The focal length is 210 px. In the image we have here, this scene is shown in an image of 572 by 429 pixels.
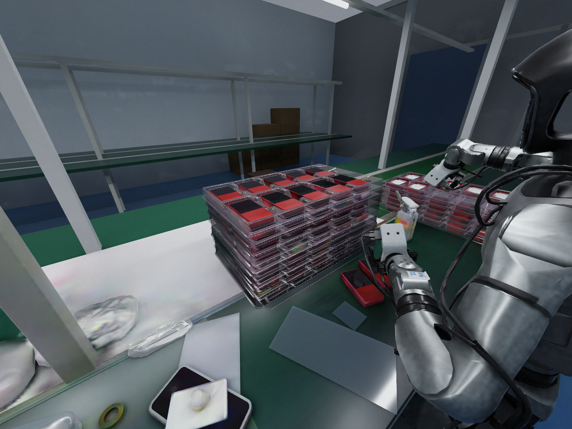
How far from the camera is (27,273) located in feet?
0.99

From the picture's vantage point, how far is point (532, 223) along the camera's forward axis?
0.24 meters

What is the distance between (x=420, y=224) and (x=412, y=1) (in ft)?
4.53

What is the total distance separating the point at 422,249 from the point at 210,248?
2.441 ft

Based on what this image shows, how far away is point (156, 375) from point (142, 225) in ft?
2.31

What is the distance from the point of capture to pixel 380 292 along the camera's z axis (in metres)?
0.56

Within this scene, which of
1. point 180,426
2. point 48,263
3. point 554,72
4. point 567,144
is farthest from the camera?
point 48,263

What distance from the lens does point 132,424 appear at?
0.33 m

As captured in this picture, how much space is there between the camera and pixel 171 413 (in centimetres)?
33.2

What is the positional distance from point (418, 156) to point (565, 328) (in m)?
2.21

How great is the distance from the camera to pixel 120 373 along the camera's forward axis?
0.40m

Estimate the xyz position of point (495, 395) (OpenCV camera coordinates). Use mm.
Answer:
(204, 176, 206)

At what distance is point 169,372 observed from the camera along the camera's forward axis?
398mm

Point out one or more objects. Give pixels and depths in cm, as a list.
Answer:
- grey metal post [45, 308]: 32.6 cm
- smartphone [183, 380]: 37.6 cm
- white knobbed plate [211, 401]: 34.5 cm
- dispenser bottle [408, 221]: 73.5 cm
- translucent film sheet [336, 352]: 42.4 cm

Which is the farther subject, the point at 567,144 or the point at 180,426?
the point at 180,426

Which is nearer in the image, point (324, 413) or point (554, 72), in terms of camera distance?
point (554, 72)

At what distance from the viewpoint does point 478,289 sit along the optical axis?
0.24m

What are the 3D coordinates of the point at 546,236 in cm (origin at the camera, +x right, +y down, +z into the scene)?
(27.9, 2.3, 22.6)
